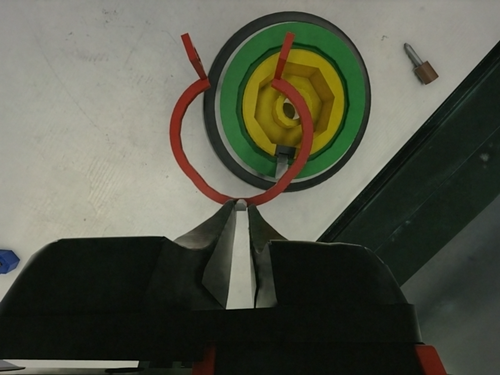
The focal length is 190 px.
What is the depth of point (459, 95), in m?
0.240
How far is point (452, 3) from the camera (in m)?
0.205
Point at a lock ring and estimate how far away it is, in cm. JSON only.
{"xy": [193, 176], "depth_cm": 15.1}
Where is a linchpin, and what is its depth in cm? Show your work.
Pixel: (426, 75)
Endpoints: (404, 43), (432, 81)
Size in the image = √((432 - 404)² + (81 - 43)²) = 47 px
Real size ≈ 5.2 cm
Depth = focal length · real size / size in the image = 190 · 5.2 / 47 = 21.0 cm
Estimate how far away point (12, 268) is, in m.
0.257
